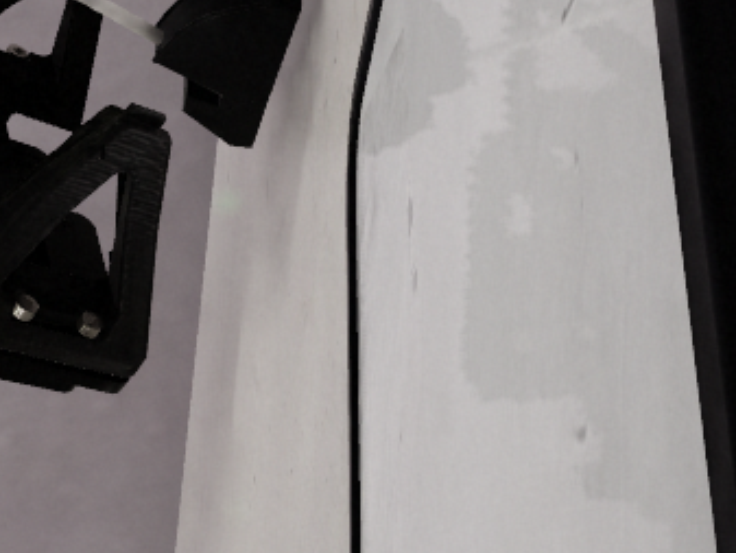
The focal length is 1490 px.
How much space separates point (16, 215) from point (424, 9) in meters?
0.203

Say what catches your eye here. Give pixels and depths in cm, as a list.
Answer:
- easel (232,29): 44.2 cm

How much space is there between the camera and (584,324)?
0.130 meters

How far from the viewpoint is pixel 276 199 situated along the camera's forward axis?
0.490m

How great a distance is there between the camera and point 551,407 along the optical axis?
0.463 feet

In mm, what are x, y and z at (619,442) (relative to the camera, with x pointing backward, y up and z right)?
(-118, -13, 20)

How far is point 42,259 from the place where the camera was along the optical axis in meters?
0.475

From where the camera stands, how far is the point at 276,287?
0.474 m

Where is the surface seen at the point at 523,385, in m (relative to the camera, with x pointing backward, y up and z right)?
(-0.154, -0.011, 0.016)

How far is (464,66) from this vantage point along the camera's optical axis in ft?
0.650

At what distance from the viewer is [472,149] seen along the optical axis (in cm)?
18.9

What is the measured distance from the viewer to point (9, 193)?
415mm
